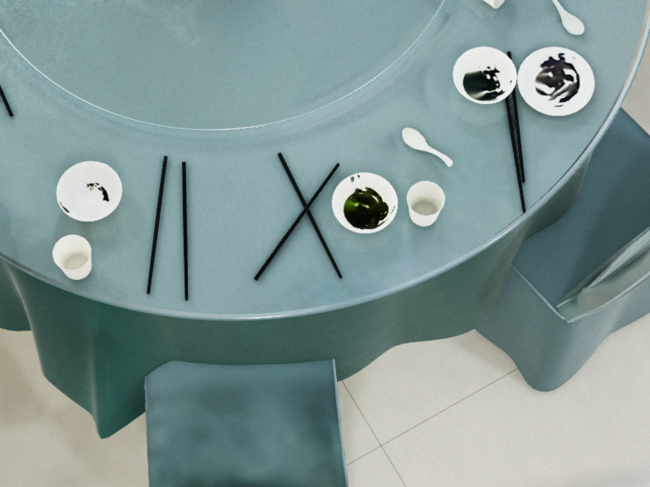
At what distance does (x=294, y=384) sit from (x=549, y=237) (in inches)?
23.45

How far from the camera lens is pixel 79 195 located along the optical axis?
2917 millimetres

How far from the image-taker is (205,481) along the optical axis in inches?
120.10

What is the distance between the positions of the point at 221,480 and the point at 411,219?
0.625 metres

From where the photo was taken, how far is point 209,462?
10.053ft

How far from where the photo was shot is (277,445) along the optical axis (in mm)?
3074

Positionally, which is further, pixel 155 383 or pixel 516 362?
pixel 516 362

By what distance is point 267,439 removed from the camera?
10.101ft

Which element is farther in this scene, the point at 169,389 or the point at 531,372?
the point at 531,372

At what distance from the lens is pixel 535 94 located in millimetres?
2995

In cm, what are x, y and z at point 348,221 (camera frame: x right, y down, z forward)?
(4.2, -4.0, 289.5)

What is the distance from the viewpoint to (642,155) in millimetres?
3296

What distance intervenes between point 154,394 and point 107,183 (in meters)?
0.455

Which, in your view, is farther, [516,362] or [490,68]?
[516,362]

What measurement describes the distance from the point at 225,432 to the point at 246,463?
0.074 m

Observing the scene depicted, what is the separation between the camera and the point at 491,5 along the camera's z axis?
3.043 metres

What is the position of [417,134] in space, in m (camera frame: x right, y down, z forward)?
(0.171, -0.200, 2.963)
